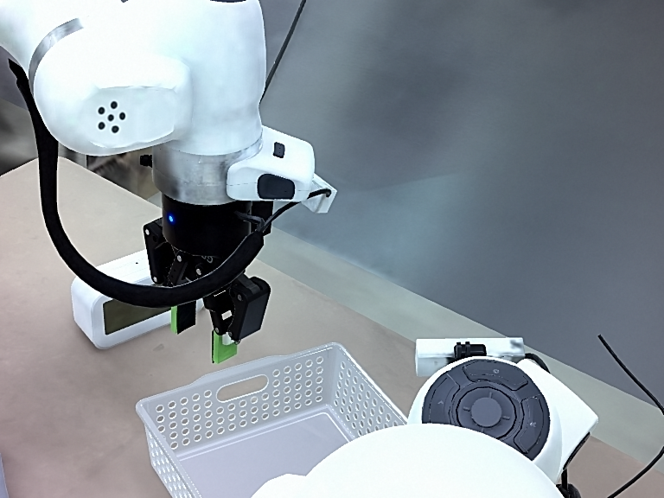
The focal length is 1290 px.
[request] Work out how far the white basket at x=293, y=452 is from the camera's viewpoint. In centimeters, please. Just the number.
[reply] 123
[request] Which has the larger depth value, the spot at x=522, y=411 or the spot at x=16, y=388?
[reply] spot at x=16, y=388
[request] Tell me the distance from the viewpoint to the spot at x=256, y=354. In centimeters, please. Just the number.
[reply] 135
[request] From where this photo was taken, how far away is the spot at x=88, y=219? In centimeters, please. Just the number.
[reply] 153
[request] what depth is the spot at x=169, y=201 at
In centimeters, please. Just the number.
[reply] 105
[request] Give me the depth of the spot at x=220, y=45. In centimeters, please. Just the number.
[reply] 95
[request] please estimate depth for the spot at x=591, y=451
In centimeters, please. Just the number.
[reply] 126
